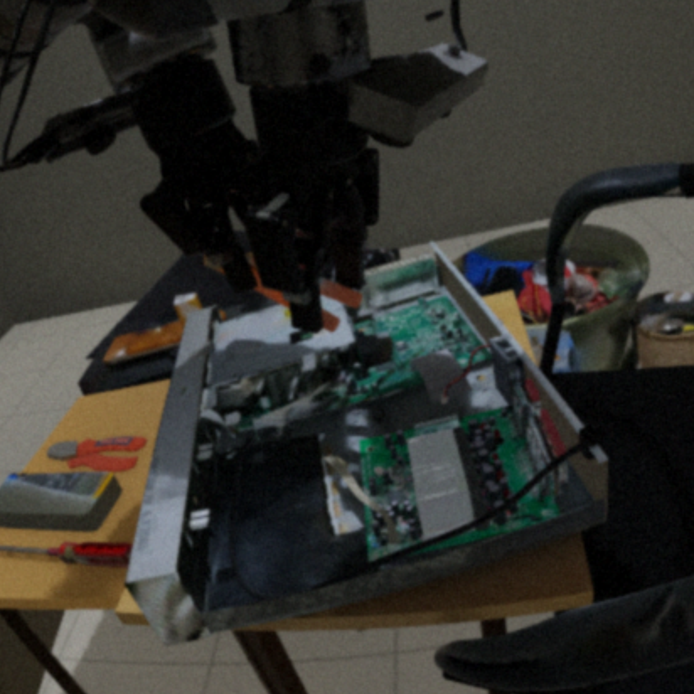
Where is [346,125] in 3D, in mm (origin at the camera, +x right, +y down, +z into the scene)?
(1, -134, 383)

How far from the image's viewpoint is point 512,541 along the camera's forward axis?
16.78 inches

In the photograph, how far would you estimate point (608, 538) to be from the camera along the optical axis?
56.4 centimetres

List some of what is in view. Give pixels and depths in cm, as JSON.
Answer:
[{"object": "grey rectangular box", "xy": [61, 496], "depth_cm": 71.5}]

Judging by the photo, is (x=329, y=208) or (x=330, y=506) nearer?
(x=329, y=208)

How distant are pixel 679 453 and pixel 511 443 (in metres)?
0.240

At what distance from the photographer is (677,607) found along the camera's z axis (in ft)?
0.886

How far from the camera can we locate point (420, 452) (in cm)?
49.5

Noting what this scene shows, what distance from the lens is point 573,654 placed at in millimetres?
286

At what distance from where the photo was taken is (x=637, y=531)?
559 mm

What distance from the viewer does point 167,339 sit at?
1013 mm

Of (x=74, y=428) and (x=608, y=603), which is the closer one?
(x=608, y=603)

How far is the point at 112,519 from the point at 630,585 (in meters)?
0.549

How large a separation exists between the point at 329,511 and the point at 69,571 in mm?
331

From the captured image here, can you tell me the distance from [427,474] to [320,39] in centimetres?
30.3

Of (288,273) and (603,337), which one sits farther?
(603,337)

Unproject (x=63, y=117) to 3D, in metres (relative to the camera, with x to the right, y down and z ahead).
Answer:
(-0.217, -0.175, 0.447)

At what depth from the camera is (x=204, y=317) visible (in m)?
0.748
